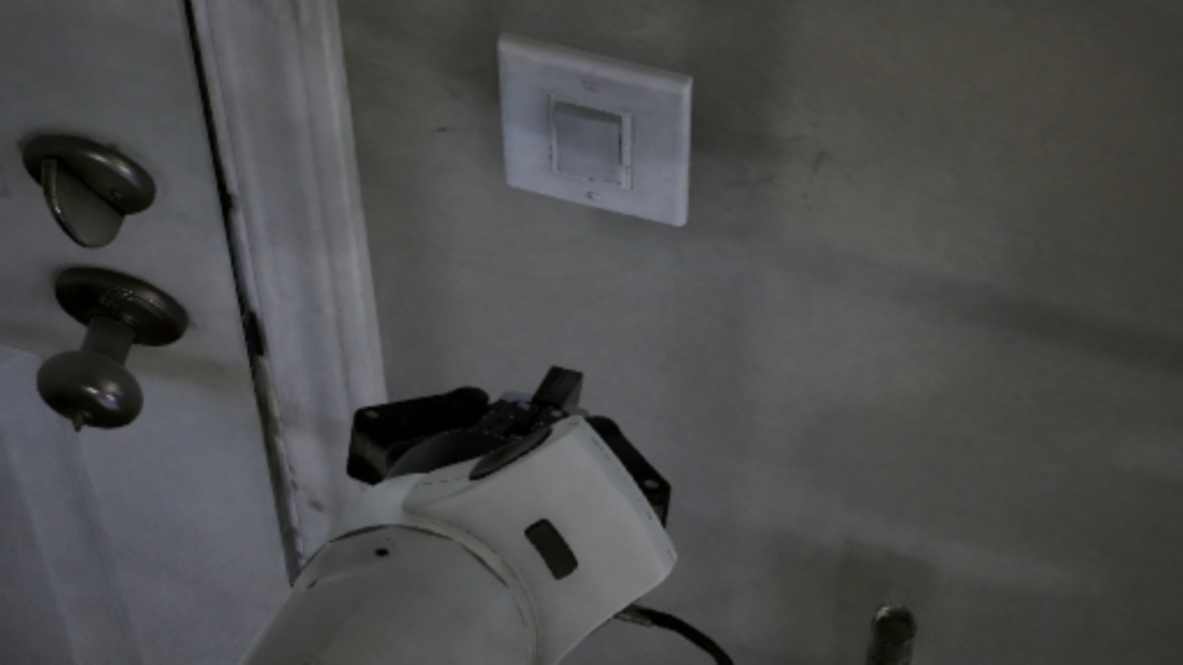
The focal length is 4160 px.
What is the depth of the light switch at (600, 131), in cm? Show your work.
Actual span ≈ 7.9 cm
Edge pixels: (501, 108), (690, 152)
Apparent span = sqrt((690 - 501)^2 + (152 - 108)^2) = 194 px
Depth = focal length * actual span / apparent span = 4160 * 7.9 / 194 = 169.4 cm
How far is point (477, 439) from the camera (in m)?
1.493
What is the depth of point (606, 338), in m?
1.874
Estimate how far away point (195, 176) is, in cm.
186.1
